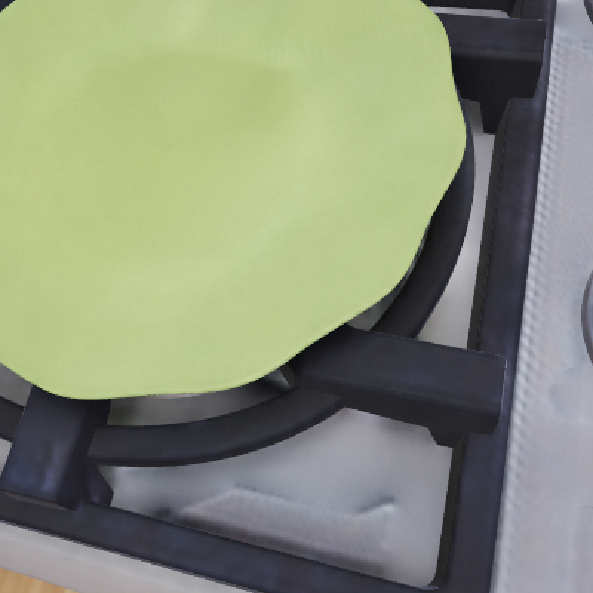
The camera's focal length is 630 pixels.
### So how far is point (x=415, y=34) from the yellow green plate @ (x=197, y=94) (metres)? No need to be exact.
0.04

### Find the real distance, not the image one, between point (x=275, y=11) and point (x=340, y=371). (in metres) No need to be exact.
0.07

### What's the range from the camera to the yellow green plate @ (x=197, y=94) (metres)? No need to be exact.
0.12

